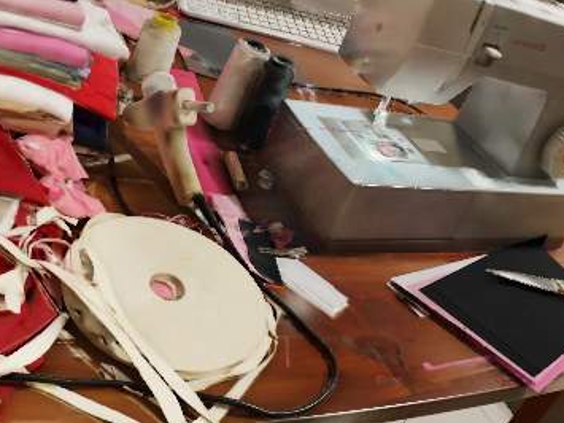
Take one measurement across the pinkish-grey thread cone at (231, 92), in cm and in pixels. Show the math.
Physical size ≈ 11.8 cm
Endpoints: (214, 127), (257, 39)
Size in pixels = sqrt((257 - 214)^2 + (127 - 39)^2) = 98 px
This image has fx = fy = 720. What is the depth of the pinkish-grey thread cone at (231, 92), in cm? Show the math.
Depth = focal length * physical size / size in pixels = 720 * 11.8 / 98 = 86.7 cm
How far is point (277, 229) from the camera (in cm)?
72.5
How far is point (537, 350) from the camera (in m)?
0.72
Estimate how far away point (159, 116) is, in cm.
69.4
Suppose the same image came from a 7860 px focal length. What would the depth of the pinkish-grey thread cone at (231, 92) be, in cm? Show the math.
Depth = focal length * physical size / size in pixels = 7860 * 11.8 / 98 = 946.4 cm
